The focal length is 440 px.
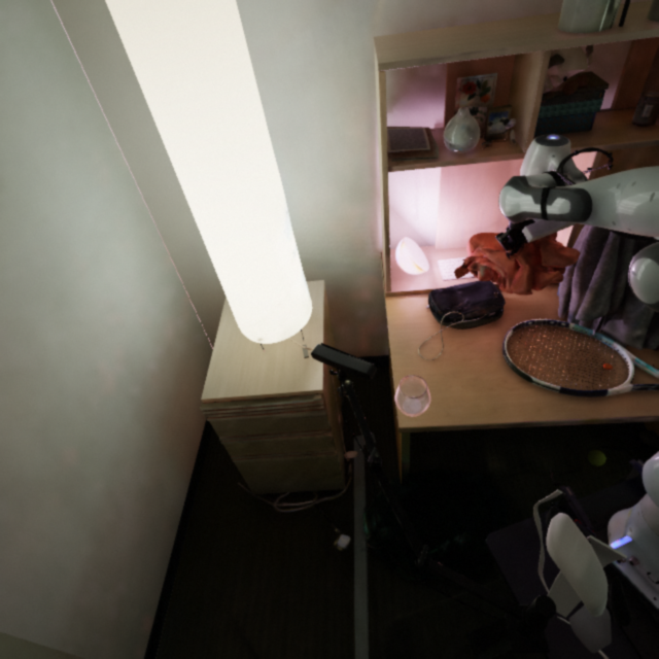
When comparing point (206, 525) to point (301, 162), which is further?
point (206, 525)

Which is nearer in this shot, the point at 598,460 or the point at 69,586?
the point at 69,586

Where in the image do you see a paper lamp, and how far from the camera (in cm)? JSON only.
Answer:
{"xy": [173, 38], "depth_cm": 85.9}

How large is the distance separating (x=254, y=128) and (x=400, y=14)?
60.0 cm

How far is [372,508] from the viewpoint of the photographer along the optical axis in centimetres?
180.7

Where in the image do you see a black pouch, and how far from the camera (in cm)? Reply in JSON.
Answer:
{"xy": [456, 300], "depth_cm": 149.9}

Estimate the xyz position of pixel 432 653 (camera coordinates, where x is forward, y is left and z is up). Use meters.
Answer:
(1.492, -0.349, -1.093)

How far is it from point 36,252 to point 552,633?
1458mm

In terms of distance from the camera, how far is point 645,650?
0.830 metres

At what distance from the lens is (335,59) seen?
1.331m

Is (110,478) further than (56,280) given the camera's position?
Yes

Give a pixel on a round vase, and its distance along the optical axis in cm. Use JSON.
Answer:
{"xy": [464, 129], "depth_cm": 122.2}

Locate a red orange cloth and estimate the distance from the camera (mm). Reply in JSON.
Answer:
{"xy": [553, 256], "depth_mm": 1189}

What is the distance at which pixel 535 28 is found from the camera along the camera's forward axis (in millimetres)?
1128

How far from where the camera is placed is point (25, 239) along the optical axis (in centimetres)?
109.9

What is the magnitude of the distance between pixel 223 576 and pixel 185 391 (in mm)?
759

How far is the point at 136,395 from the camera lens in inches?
61.22

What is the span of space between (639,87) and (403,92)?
0.695m

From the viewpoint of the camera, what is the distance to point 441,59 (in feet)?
3.507

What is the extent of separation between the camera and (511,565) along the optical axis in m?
0.966

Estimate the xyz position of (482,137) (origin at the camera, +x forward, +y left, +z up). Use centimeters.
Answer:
(133.1, -46.0, 57.8)

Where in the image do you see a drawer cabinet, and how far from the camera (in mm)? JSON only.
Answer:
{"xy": [232, 443], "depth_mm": 1604}
